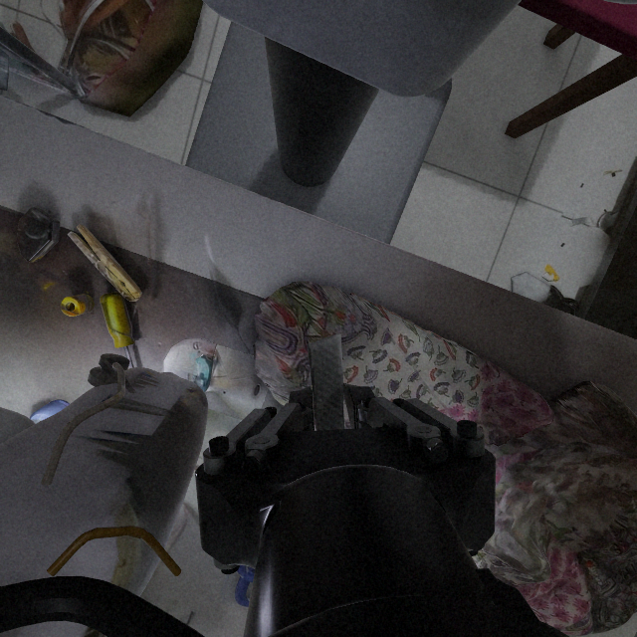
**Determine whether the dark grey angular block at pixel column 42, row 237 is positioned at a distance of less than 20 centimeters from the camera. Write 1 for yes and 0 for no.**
0

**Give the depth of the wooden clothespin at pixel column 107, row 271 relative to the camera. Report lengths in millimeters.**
It's 324 millimeters away.

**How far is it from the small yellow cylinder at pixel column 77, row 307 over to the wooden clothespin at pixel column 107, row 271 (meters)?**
It's about 0.038 meters.

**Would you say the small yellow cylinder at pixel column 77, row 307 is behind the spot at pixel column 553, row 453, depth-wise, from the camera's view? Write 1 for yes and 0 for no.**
0

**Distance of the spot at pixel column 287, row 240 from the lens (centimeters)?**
The spot at pixel column 287, row 240 sits about 34.2 centimeters away.

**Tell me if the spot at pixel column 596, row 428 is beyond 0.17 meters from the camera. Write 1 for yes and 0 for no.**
1

